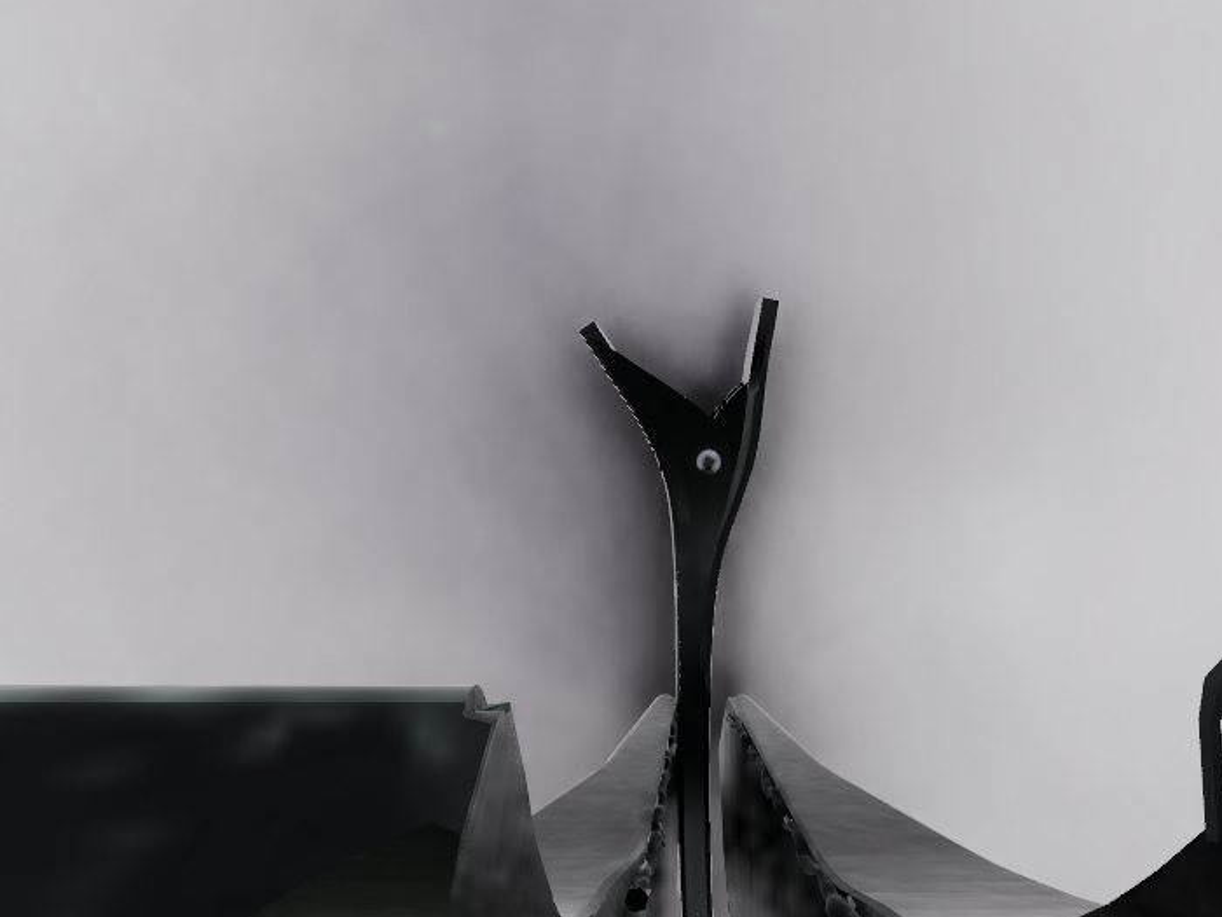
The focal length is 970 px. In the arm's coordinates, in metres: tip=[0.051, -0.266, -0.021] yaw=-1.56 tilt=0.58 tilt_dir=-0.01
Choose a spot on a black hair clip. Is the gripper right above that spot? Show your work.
Black hair clip: pixel (707, 510)
Spot straight below the gripper: (697, 670)
Offset right in the picture ≈ 0.000 m
Offset up in the picture ≈ 0.023 m
Picture right, in the arm's axes = (cos(yaw), sin(yaw)) = (cos(-1.56), sin(-1.56)) = (0.011, -1.000)
Picture up, in the arm's axes = (-sin(yaw), cos(yaw)) = (1.000, 0.011)
Move = offset right × picture right + offset up × picture up = 0.000 × (0.011, -1.000) + 0.023 × (1.000, 0.011) = (0.023, 0.000) m
New position = tip + move = (0.051, -0.266) + (0.023, 0.000) = (0.074, -0.266) m
Distance to move = √(0.023² + 0.000²) = 0.023 m
Lined up (within 0.02 m)? 0.023 ≥ 0.02, so no
